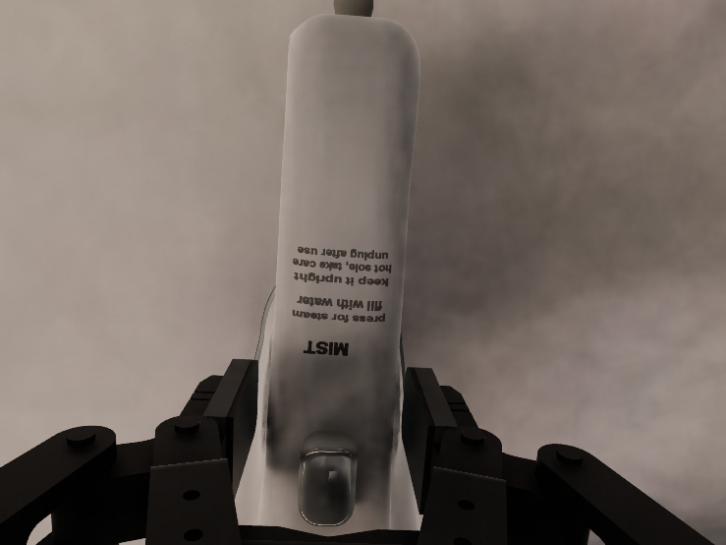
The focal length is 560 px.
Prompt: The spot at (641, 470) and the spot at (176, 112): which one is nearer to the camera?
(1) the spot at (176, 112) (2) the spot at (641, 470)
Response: 1

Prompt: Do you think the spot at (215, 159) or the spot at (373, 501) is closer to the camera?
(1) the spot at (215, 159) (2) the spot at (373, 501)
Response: 2

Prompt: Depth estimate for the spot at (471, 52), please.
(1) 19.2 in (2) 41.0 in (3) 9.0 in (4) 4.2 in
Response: 3

